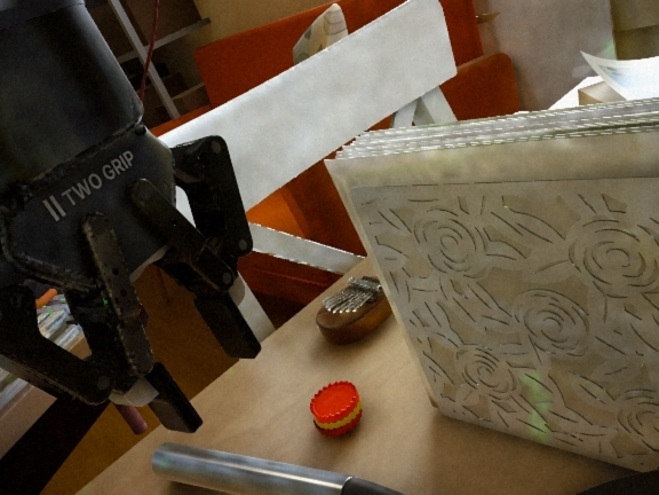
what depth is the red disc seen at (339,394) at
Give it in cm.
38.1 cm
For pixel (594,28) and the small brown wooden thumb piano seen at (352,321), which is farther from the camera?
pixel (594,28)
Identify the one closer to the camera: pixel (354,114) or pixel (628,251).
pixel (628,251)
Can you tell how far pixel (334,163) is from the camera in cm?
28.7 cm
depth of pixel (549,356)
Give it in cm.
26.7 cm
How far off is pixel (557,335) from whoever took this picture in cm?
25.6 cm
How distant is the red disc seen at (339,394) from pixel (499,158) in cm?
20.9 cm
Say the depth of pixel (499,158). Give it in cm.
22.6 cm
